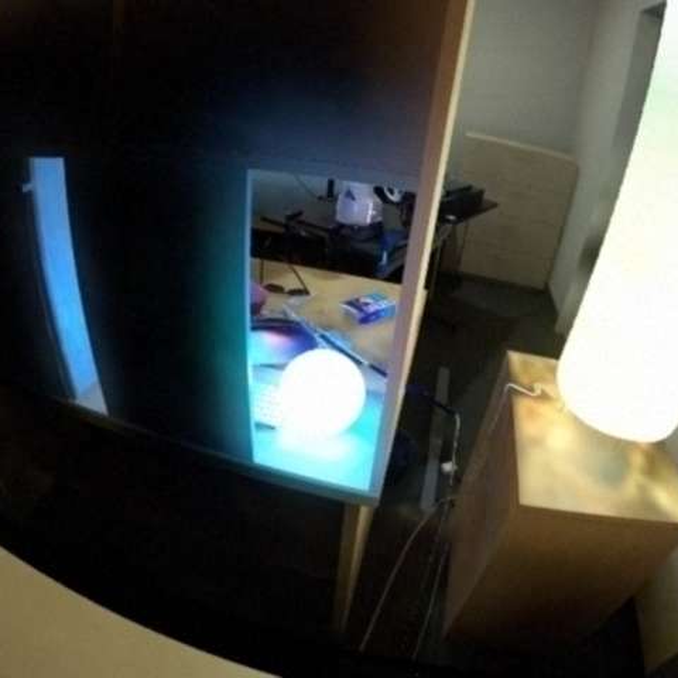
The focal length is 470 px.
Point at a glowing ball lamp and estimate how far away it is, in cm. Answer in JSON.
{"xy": [324, 406], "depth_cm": 69.8}
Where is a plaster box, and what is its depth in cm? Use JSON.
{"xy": [373, 310], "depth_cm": 114.8}
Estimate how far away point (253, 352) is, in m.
0.905
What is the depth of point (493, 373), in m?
2.407
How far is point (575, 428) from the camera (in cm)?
98.4
